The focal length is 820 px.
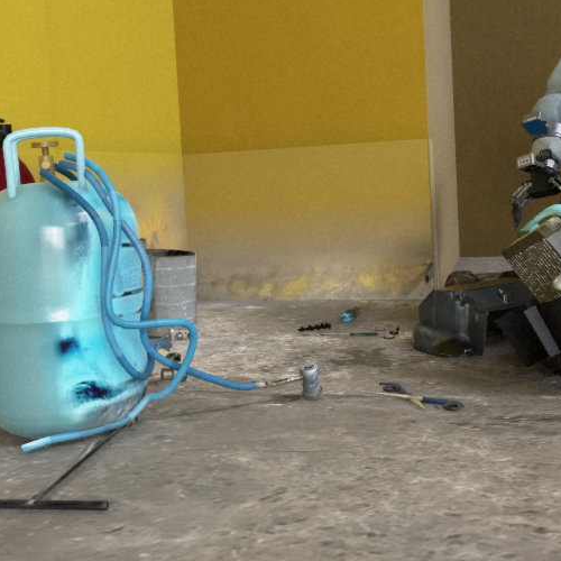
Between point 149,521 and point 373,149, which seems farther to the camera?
point 373,149

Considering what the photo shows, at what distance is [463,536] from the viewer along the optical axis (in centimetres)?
83.8

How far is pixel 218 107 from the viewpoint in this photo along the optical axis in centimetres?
240.2

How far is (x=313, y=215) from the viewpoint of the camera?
93.22 inches

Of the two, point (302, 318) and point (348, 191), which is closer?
point (302, 318)

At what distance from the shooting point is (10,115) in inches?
62.58

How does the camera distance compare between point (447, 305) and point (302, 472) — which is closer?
point (302, 472)

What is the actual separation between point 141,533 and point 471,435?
1.596ft

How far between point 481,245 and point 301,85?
125.4 centimetres

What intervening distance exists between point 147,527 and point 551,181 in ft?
3.94

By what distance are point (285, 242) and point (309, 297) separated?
17.4 centimetres

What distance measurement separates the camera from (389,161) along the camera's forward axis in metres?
2.29

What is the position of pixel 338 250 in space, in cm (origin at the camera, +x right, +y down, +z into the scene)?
(16.5, -8.6, 236.2)

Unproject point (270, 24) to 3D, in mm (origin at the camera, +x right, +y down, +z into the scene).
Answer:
(-27, -737, 2325)

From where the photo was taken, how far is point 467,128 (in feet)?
10.53

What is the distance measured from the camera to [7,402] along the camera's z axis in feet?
3.82

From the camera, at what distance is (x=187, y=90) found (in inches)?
95.29
